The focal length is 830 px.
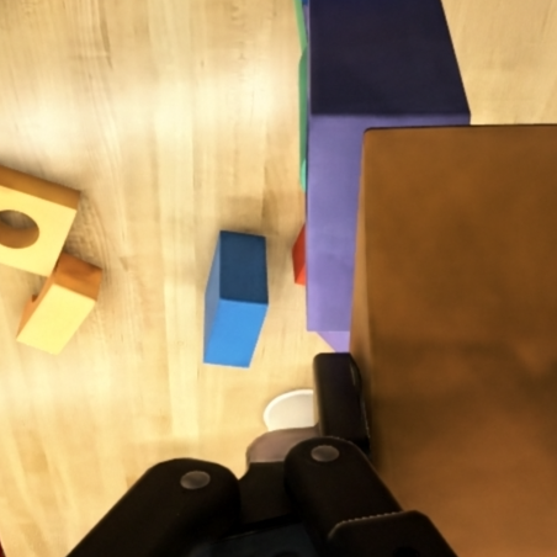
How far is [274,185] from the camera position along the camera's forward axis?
629mm

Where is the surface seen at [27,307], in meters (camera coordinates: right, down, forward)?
(-0.208, 0.024, 0.693)

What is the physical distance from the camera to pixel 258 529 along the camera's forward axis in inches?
4.44

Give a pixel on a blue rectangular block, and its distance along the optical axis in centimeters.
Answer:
[231,337], 63.3 centimeters

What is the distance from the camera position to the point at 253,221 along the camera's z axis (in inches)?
25.73

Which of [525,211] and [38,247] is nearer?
[525,211]

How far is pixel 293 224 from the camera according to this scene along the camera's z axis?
65.8 cm

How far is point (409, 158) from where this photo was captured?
137mm

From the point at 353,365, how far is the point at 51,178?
50.5 cm

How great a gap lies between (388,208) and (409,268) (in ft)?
0.034

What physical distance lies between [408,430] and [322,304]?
0.097 m

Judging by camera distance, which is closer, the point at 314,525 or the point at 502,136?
the point at 314,525

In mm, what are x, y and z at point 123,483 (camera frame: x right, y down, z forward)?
(-168, 222, 908)

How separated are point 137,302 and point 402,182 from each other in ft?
1.946

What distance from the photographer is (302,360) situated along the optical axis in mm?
775

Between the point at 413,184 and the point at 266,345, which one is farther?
the point at 266,345

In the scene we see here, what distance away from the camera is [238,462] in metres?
0.889

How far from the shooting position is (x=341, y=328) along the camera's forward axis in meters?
0.239
